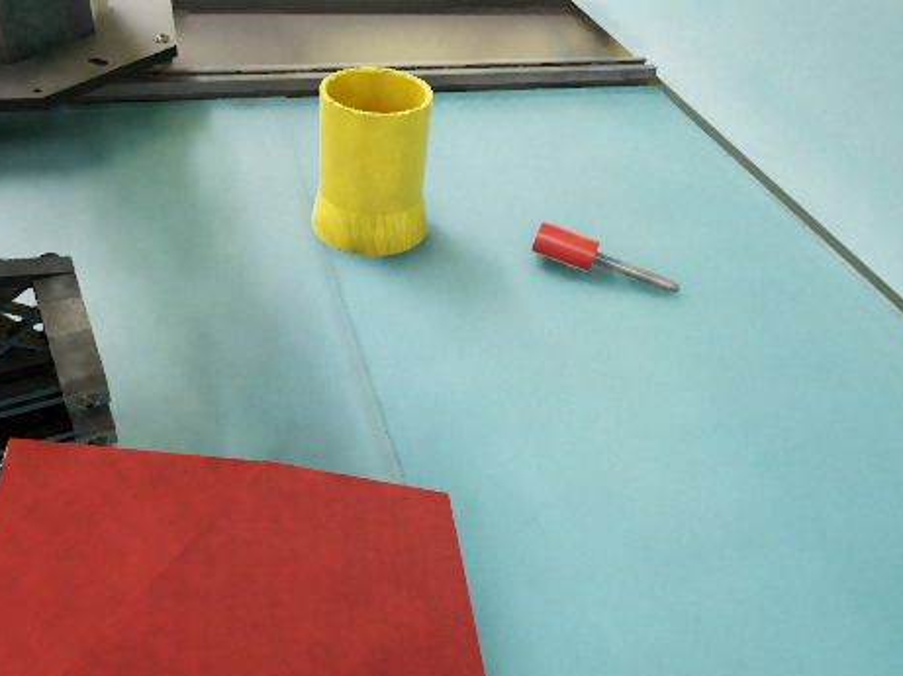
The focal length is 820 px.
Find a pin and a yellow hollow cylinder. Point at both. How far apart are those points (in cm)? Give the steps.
Pin: at (578, 245), depth ≈ 34.6 cm
Yellow hollow cylinder: at (382, 193), depth ≈ 33.4 cm
Gap across the image ≈ 8.4 cm
Depth gap = 34.6 - 33.4 = 1.2 cm
Distance = √(gap across the image² + depth gap²) = √(8.4² + 1.2²) = 8.5 cm
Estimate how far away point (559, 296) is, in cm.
34.0
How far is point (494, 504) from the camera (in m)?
0.255
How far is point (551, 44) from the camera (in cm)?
57.5
